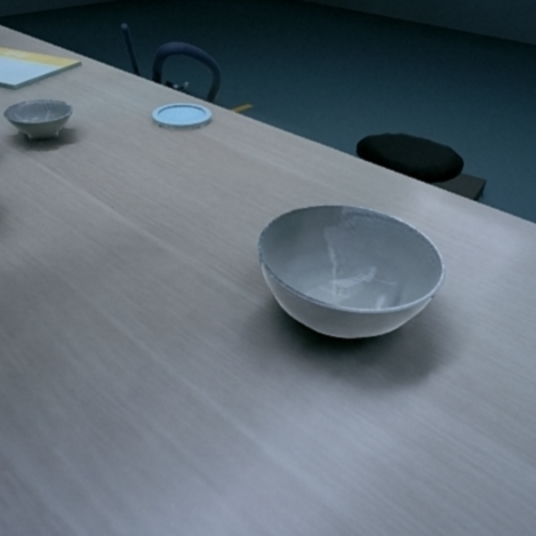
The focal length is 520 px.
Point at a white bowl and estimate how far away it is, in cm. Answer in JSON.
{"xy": [327, 292], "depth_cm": 38.9}
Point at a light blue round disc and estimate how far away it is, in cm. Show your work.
Location: (188, 111)
Opposite edges: (152, 116), (212, 116)
Size in the image = 212 - 152 = 60 px
Physical size: about 7.7 cm
Depth = focal length * physical size / size in the image = 520 * 7.7 / 60 = 66.7 cm
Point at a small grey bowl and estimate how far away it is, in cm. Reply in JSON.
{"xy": [41, 111], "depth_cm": 62.2}
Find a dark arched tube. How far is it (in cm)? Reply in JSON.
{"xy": [159, 70], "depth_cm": 232.3}
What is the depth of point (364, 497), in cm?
26.6
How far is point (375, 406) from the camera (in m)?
0.313
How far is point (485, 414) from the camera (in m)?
0.311
